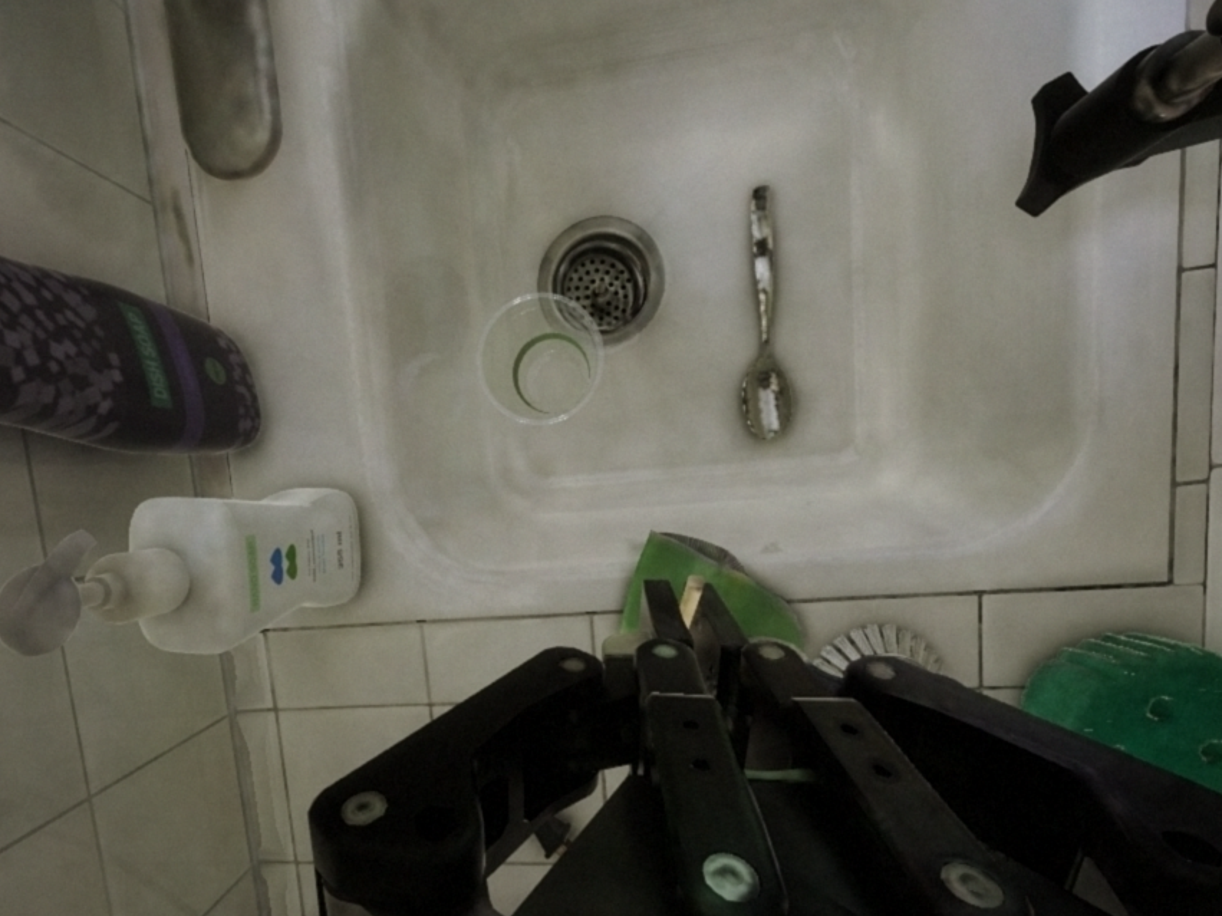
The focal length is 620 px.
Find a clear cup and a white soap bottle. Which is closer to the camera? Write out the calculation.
Clear cup: at (579, 366), depth: about 56.3 cm
White soap bottle: at (250, 547), depth: about 28.8 cm
Compare the depths: 28.8 < 56.3
Closer to the camera: white soap bottle
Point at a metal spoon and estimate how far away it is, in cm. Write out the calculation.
Pixel: (761, 411)
Opposite edges: (767, 185), (767, 439)
Size in the image = 439 - 185 = 254 px
Physical size: about 21.1 cm
Distance from the camera = focal length * physical size / size in the image = 620 * 21.1 / 254 = 51.5 cm
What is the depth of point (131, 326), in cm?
30.7
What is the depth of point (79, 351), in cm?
27.1
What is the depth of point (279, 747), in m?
0.432
